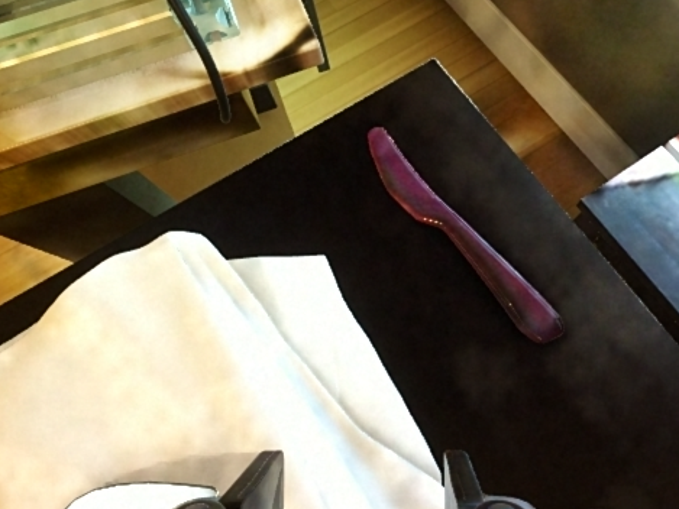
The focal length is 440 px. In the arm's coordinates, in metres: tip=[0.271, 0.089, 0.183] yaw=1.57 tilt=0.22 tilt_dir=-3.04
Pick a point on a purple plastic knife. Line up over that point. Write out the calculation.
Purple plastic knife: at (523, 302)
Where the gripper would land: (383, 440)
Offset right in the image ≈ 0.081 m
Offset up in the image ≈ 0.074 m
Image right, in the arm's axes = (cos(yaw), sin(yaw)) = (cos(1.57), sin(1.57)) = (0.001, 1.000)
Image up, in the arm's axes = (-sin(yaw), cos(yaw)) = (-1.000, 0.001)
Move = offset right × image right + offset up × image up = 0.081 × (0.001, 1.000) + 0.074 × (-1.000, 0.001) = (-0.074, 0.081) m
New position = tip + move = (0.271, 0.089) + (-0.074, 0.081) = (0.197, 0.170) m
Length of the move = √((-0.074)² + 0.081²) = 0.110 m
Already lined up (within 0.02 m)? 0.110 ≥ 0.02, so no
